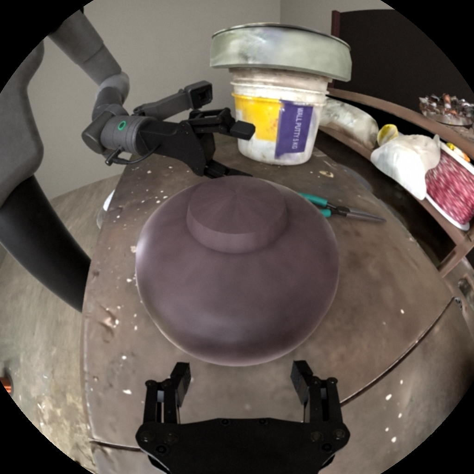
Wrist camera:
<question>Moving forward 7 cm along where it's aimed, does the hand stay short of the green round cover near <294, 49>?
a) No
b) Yes</question>
<answer>a</answer>
<question>how far is the point at <75, 260> off the gripper centerline, left or right?
a) left: 32.4 cm
b) right: 32.4 cm</question>
<answer>a</answer>
<question>Align with the green round cover near <294, 49>: left or right?
a) left
b) right</question>
<answer>b</answer>
<question>What's the left-right separation from the fingertips to the white plastic bag near <397, 148>?
a) right: 22.4 cm
b) left: 22.4 cm</question>
<answer>a</answer>
<question>Compute the distance along the gripper's forward axis from the finger tips to the white plastic bag near <397, 148>.
a) 6.9 cm
b) 4.3 cm</question>
<answer>a</answer>
